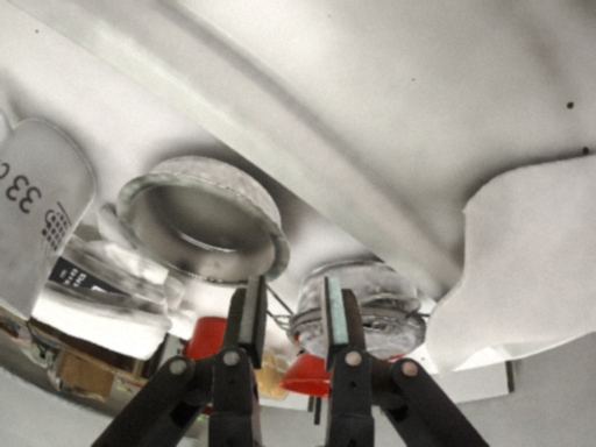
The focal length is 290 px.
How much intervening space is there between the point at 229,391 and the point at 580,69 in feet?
0.58

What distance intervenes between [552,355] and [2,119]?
125.9 cm

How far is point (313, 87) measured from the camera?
102mm

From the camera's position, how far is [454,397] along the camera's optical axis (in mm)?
782

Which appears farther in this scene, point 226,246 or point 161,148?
point 226,246

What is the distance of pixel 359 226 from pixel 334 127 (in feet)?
0.14

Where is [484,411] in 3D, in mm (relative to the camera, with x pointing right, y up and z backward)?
(628, -632, -702)

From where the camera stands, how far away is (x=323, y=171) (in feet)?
0.34

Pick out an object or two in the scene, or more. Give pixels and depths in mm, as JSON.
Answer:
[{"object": "steel colander", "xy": [373, 313], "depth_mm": 160}, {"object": "small round metal container", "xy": [170, 221], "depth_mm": 183}]

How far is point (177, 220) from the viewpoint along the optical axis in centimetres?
18.1

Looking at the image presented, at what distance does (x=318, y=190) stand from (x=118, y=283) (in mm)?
186

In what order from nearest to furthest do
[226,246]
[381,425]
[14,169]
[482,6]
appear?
[482,6] → [14,169] → [226,246] → [381,425]

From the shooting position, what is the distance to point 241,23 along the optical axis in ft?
0.28

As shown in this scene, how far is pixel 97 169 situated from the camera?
6.03 inches

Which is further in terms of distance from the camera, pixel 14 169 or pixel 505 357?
pixel 505 357

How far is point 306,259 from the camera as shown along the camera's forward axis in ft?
0.65

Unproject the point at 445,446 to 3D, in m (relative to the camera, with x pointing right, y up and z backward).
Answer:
(0.043, -0.065, -0.061)

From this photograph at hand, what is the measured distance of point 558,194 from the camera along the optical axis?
0.10 m
